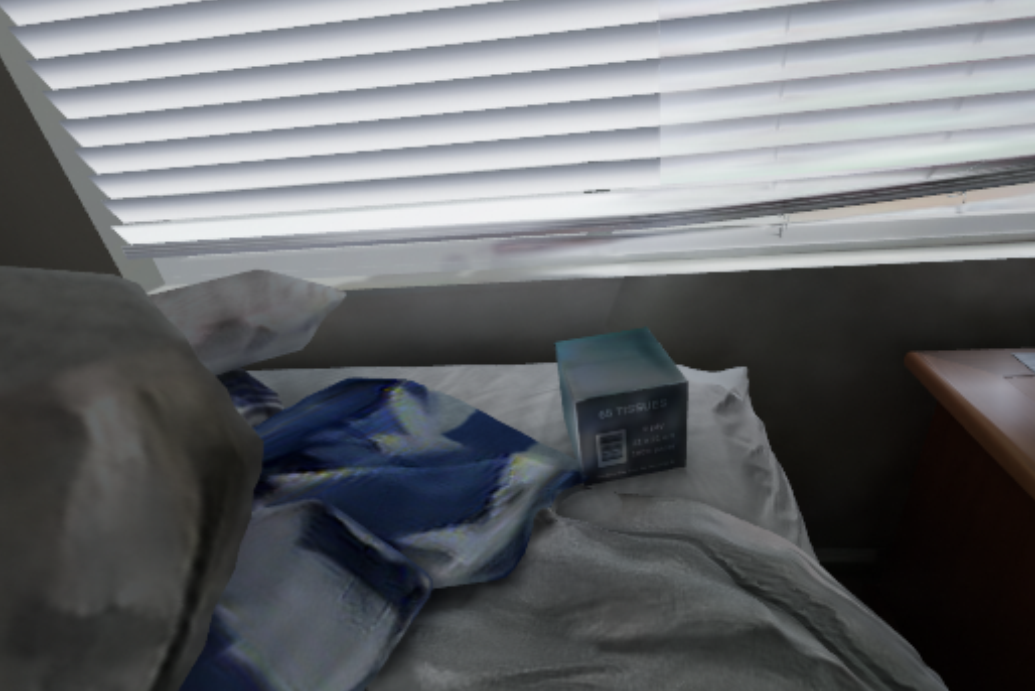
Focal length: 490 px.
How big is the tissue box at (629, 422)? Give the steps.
Actual size ~ 16.1 cm
Endpoints: (614, 332), (638, 475)
Size in pixels = sqrt((638 - 614)**2 + (475 - 332)**2) = 145 px
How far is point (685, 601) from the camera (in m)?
0.366
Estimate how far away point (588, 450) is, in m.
0.490
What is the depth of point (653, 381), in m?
0.479
